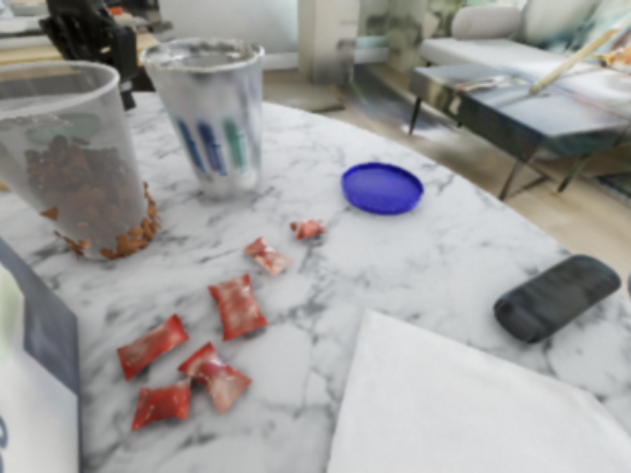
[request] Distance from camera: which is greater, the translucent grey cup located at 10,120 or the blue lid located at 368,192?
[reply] The blue lid
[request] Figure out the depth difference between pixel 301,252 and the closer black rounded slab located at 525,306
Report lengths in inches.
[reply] 2.2 inches
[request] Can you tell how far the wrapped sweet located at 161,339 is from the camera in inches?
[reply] 7.2 inches
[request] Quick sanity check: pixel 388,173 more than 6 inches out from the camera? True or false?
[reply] True
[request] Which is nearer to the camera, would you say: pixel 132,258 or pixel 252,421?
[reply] Pixel 252,421
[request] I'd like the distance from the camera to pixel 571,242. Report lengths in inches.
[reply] 53.0 inches
